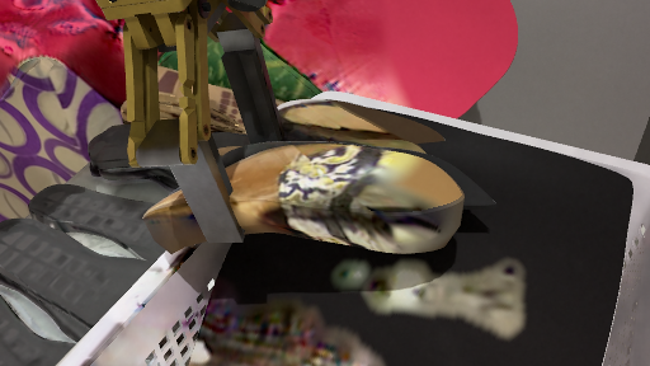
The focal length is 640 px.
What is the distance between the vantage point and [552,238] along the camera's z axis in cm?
42.5

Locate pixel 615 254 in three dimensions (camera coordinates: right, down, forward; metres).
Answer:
(0.194, 0.048, 0.425)

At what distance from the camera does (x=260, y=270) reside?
0.459 m

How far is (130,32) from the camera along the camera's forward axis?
0.292 m

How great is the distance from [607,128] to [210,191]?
5.714ft

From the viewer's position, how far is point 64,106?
3.182ft

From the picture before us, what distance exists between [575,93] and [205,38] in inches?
66.59

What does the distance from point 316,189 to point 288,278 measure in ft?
0.410

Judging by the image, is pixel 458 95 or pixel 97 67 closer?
pixel 458 95

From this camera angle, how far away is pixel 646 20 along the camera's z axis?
63.87 inches

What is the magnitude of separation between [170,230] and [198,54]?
0.405 feet

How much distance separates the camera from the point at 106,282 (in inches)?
23.19

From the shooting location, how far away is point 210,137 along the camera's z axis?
0.321 meters

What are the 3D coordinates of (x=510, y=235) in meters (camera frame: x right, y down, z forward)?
(0.123, 0.035, 0.422)

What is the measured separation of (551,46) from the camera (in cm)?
175.1

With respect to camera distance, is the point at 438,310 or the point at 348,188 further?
the point at 438,310

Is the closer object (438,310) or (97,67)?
(438,310)

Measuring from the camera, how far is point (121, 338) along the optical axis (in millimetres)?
403

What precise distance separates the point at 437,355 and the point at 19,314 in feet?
1.338

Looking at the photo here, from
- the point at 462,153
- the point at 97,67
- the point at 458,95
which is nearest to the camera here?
the point at 462,153

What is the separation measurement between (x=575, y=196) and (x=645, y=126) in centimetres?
150.3

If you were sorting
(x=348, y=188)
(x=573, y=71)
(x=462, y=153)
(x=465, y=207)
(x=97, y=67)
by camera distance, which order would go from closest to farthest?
(x=348, y=188) < (x=465, y=207) < (x=462, y=153) < (x=97, y=67) < (x=573, y=71)

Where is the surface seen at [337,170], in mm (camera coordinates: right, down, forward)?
(7, -7, 357)
